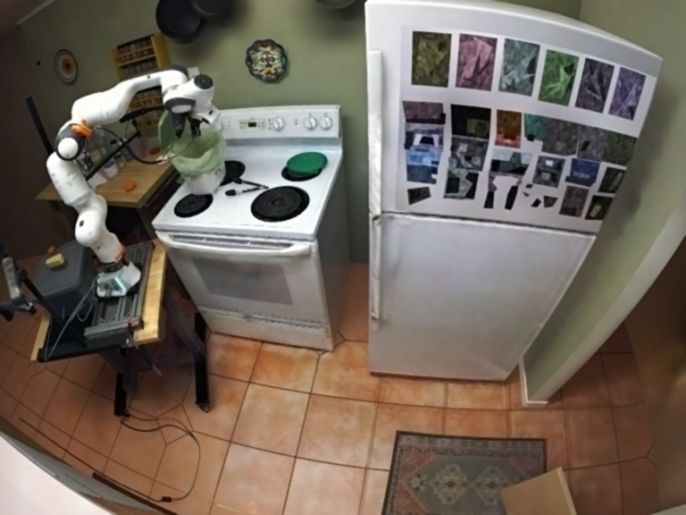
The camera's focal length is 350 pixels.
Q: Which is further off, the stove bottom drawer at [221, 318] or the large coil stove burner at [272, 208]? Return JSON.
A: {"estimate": "stove bottom drawer"}
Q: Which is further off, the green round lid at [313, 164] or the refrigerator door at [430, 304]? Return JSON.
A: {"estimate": "green round lid"}
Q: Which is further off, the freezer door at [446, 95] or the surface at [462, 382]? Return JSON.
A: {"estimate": "surface at [462, 382]"}
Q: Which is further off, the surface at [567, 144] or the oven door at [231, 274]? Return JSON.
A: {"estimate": "oven door at [231, 274]"}
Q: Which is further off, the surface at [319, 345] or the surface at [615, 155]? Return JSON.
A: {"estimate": "surface at [319, 345]"}
